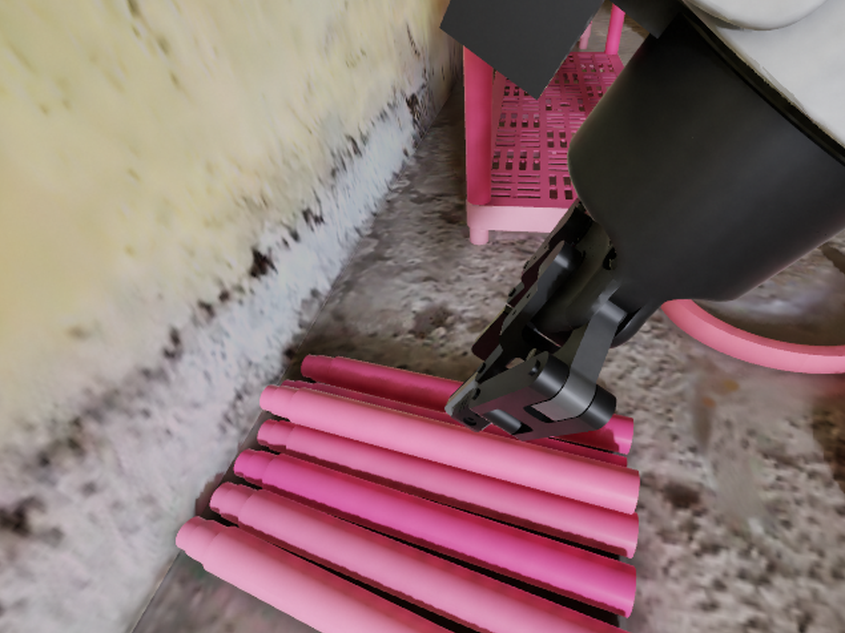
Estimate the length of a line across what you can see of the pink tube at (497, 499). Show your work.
True span ≈ 24.3 cm
Opposite edges: (258, 437), (637, 536)
Span in the image = √((637 − 258)² + (536 − 437)²) = 392 px
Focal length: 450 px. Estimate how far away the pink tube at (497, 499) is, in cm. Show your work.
Distance = focal length × true span / span in the image = 450 × 24.3 / 392 = 27.9 cm
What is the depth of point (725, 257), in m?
0.11
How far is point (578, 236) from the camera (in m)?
0.17
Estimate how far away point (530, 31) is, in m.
0.09
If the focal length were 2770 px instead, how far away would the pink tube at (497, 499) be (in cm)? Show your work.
Distance = focal length × true span / span in the image = 2770 × 24.3 / 392 = 171.7 cm
